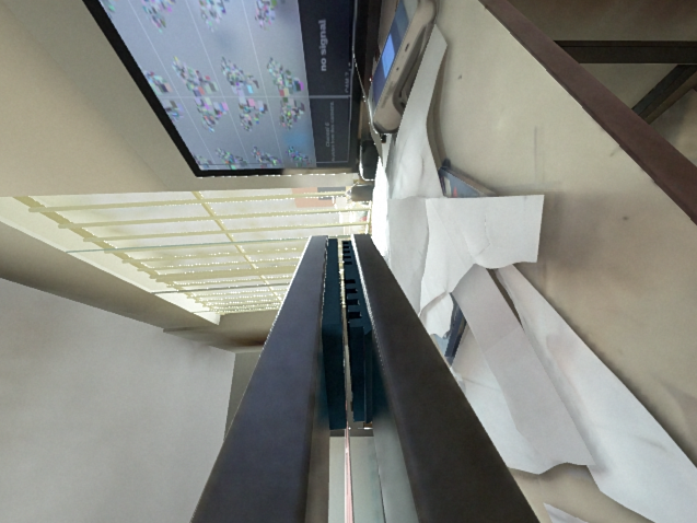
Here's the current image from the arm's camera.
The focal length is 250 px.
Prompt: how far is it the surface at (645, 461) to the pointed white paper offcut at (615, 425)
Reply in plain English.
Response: Best guess: 1.4 centimetres.

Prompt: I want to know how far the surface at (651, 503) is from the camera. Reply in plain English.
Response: 11.1 centimetres or so.

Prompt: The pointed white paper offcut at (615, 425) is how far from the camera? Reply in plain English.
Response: 12.3 centimetres, roughly.

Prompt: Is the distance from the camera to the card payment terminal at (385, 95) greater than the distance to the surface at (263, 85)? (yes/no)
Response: No.

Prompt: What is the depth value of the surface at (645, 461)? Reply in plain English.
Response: Roughly 11.2 centimetres.

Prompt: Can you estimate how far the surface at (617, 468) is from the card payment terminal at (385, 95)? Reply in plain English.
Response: Around 43.7 centimetres.

